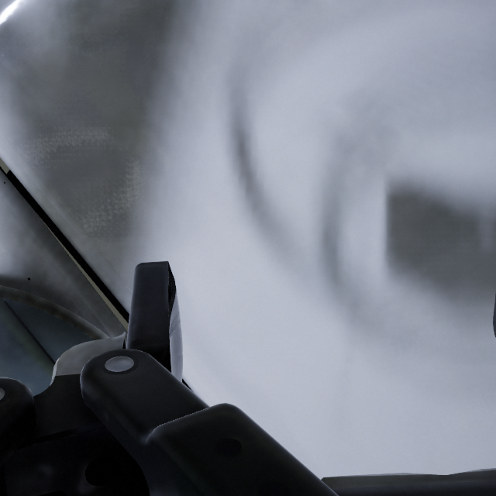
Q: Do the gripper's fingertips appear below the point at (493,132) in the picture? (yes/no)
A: Yes.
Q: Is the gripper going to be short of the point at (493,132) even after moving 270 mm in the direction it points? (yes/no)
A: No
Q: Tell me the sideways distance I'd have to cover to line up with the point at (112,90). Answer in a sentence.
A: Measured left/right from the fingertips, the point at (112,90) sits 53 mm left.
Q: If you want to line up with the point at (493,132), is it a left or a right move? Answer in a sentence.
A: Aligning the TCP with the point at (493,132) requires a shift to the right.
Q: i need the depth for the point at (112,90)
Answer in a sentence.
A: Looking through the camera, the point at (112,90) is about 307 mm away.
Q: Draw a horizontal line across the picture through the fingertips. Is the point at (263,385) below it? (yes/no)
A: Yes.
